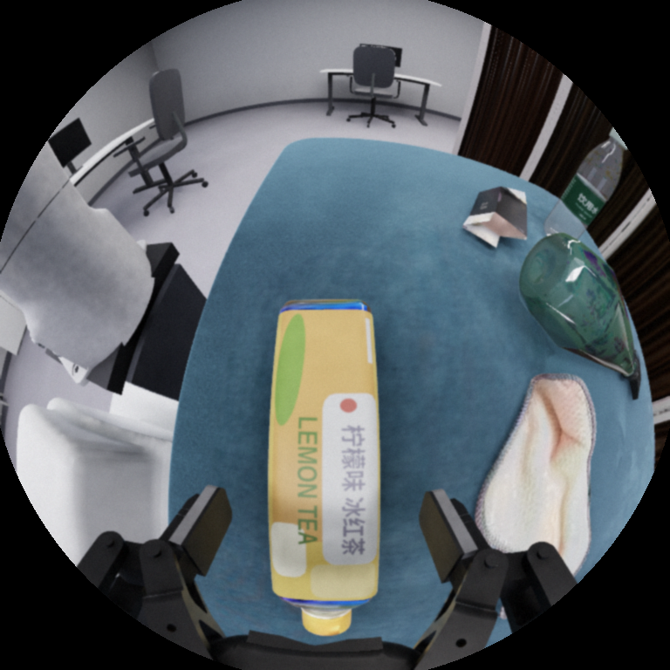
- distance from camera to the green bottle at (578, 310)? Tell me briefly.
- About 0.115 meters from the camera.
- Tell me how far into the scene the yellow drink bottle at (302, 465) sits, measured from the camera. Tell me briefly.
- Estimated at 0.097 meters.
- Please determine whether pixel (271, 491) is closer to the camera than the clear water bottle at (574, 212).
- Yep.
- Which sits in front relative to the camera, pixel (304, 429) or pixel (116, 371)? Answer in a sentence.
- The nearer one is pixel (304, 429).
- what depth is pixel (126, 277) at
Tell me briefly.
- Close to 0.157 meters.
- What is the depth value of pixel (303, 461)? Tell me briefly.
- Maybe 0.097 meters.
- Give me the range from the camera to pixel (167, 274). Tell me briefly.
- 0.215 meters.
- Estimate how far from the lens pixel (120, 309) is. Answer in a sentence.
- Pixel (120, 309) sits about 0.153 meters away.
